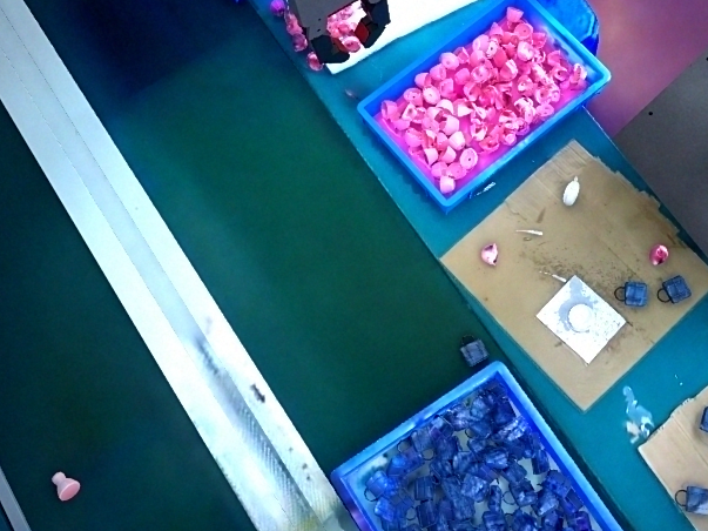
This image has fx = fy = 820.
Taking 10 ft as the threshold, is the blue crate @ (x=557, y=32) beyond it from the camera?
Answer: no
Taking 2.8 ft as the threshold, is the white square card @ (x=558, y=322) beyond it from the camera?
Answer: yes
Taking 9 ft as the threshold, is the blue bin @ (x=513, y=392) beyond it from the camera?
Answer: no
